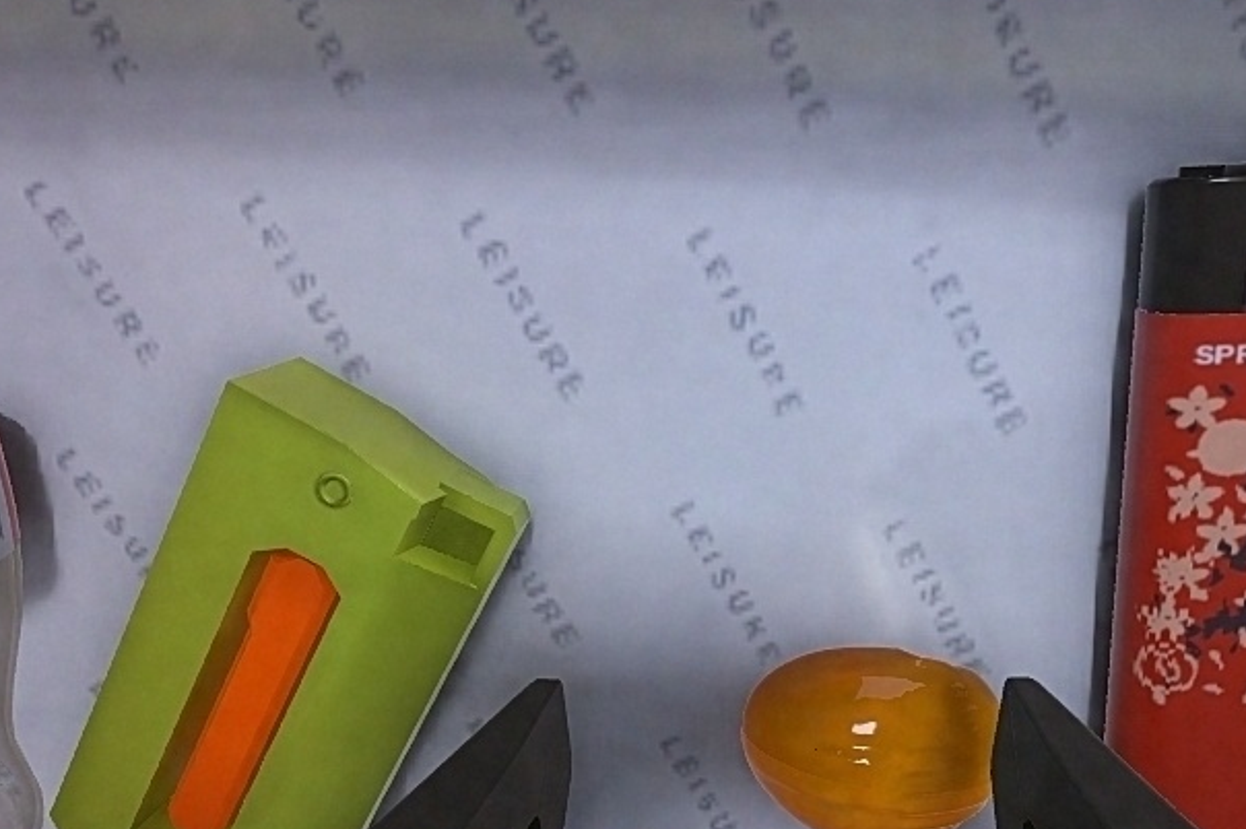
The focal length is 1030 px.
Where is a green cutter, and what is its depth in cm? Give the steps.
Pixel: (366, 590)
Edge pixels: (141, 590), (416, 734)
Size in the image = √((416 − 141)² + (734 − 590)²) = 310 px
True size ≈ 3.6 cm
Depth = focal length × true size ÷ size in the image = 1030 × 3.6 ÷ 310 = 12.0 cm
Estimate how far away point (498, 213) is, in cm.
12.4
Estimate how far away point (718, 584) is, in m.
0.135
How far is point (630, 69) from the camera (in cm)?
11.8
